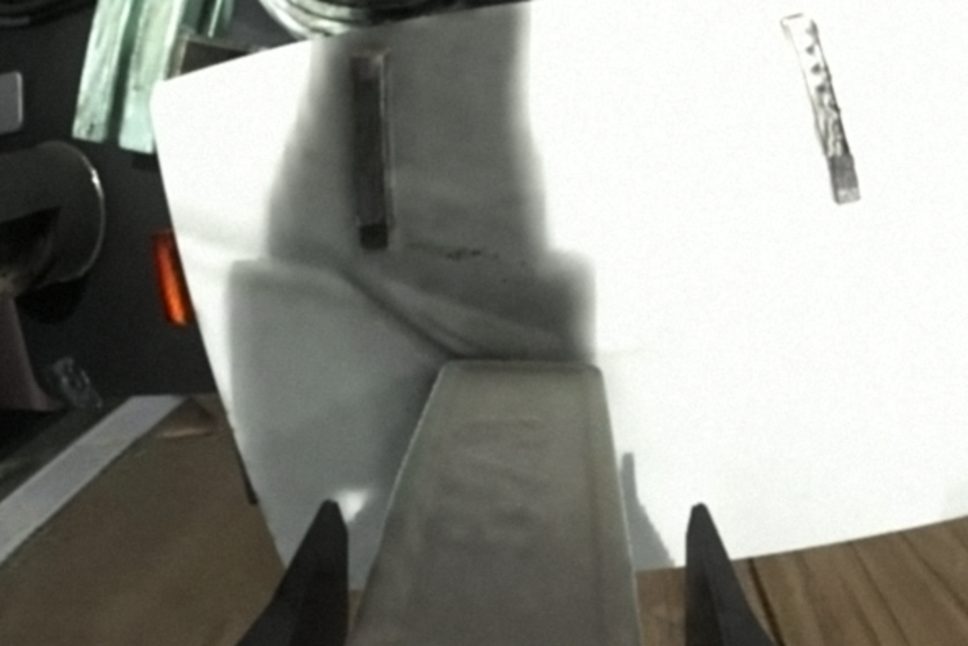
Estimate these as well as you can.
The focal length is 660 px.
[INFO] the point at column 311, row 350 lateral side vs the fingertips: left
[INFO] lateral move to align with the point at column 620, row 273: right: 3 cm
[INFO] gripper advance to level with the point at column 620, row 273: 9 cm
